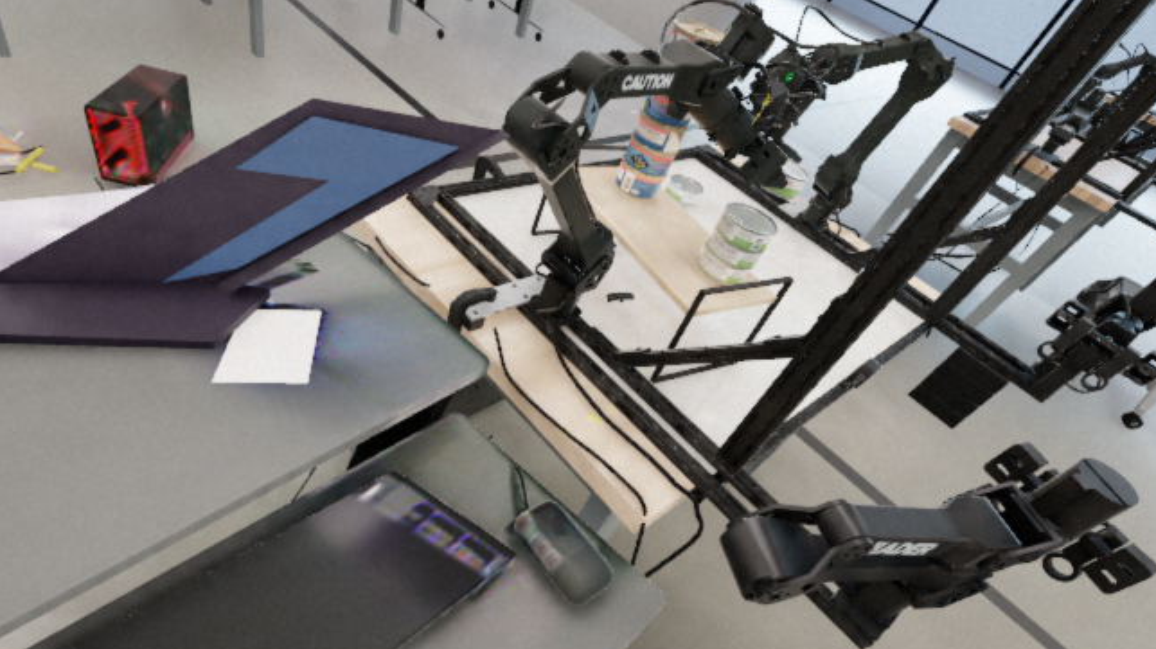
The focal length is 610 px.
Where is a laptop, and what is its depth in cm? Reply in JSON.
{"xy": [151, 247], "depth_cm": 59.7}
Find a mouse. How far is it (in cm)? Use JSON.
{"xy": [567, 576], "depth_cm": 61.2}
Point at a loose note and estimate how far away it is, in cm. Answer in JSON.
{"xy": [277, 356], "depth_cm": 62.0}
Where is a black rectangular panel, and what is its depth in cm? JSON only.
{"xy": [248, 644], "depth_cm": 50.4}
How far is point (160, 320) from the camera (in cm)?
59.5
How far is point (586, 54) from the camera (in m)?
0.663
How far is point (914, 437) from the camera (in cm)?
246.2
